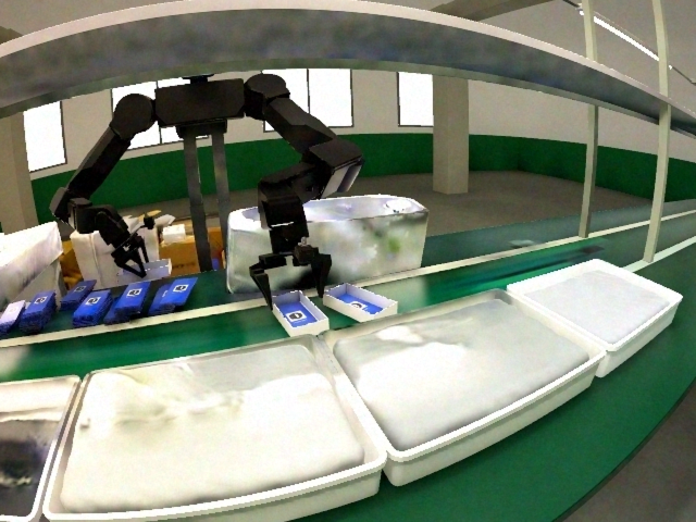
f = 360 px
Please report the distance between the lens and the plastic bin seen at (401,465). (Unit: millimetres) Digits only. 317
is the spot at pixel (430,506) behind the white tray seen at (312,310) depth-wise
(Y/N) N
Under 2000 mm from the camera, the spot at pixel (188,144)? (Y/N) Y
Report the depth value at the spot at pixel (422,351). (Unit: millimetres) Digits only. 475
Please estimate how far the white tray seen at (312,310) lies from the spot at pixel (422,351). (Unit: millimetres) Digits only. 288
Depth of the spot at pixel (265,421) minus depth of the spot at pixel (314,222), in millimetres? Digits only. -439
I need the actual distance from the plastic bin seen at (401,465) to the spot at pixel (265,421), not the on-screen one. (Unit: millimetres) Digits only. 146
